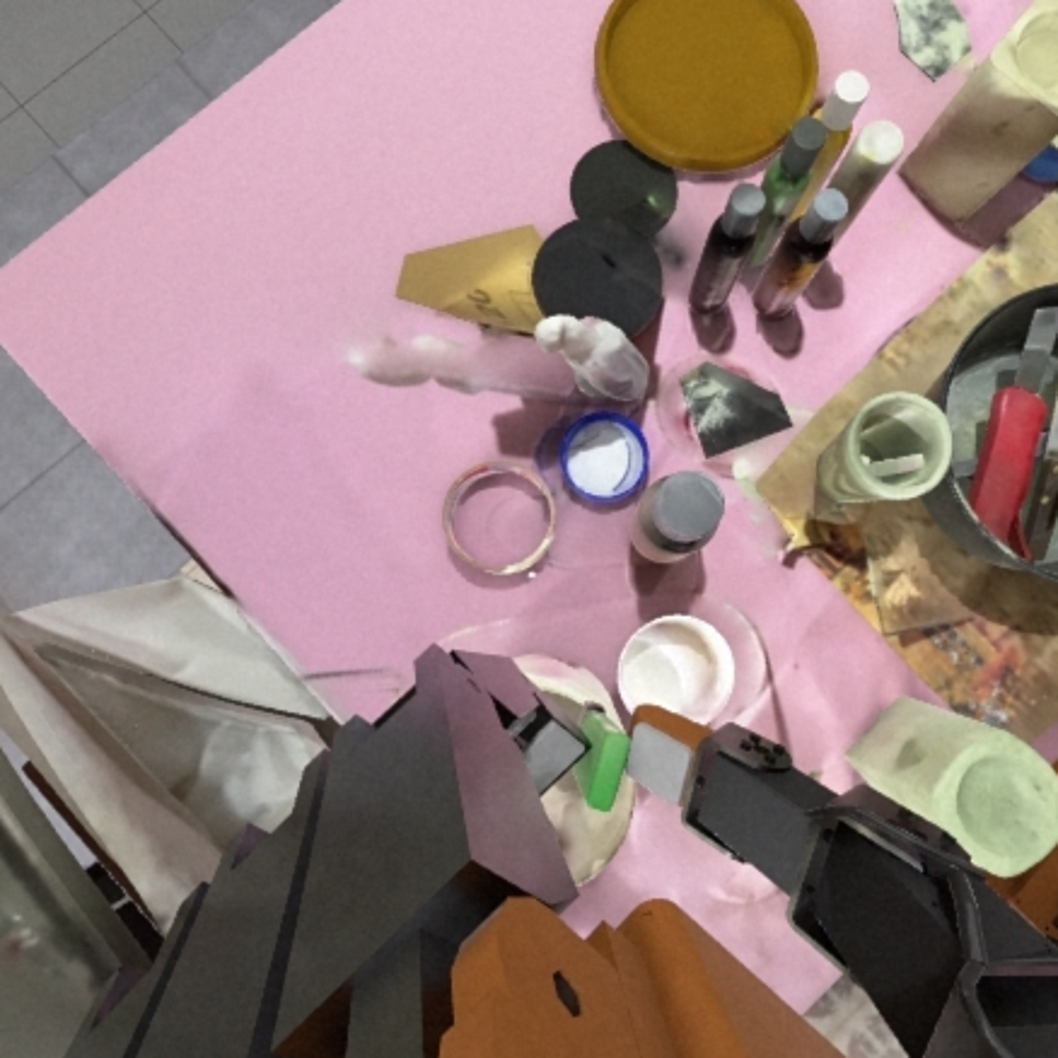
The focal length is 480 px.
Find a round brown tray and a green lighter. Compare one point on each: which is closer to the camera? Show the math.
Round brown tray: pixel (704, 73), depth ≈ 42.8 cm
Green lighter: pixel (595, 776), depth ≈ 18.0 cm
Compare the depths: 18.0 < 42.8
Answer: green lighter
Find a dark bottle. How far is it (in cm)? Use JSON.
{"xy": [716, 259], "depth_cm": 35.6}
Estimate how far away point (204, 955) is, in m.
0.084
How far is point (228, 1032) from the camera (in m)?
0.064
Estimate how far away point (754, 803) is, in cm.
15.3
